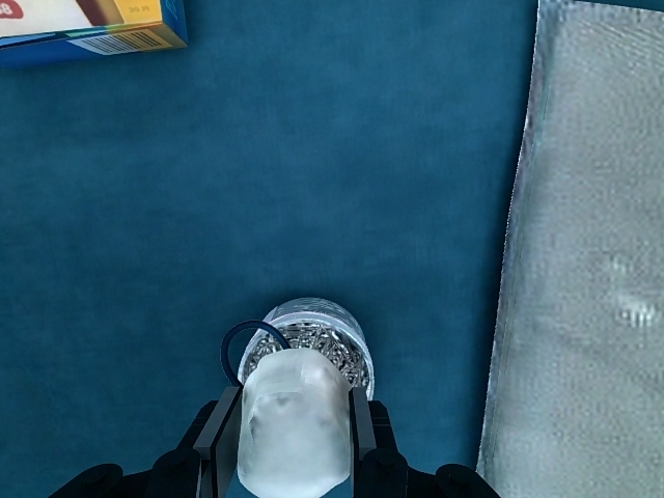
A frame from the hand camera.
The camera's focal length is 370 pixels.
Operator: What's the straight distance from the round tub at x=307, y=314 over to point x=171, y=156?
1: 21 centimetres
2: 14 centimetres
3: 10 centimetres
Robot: 3
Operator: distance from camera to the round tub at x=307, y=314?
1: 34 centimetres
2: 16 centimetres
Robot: 2
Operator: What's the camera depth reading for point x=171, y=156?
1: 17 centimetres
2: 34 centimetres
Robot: 1
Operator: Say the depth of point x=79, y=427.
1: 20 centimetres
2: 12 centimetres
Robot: 1
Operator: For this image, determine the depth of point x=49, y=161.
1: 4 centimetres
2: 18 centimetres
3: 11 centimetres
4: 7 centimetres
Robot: 2
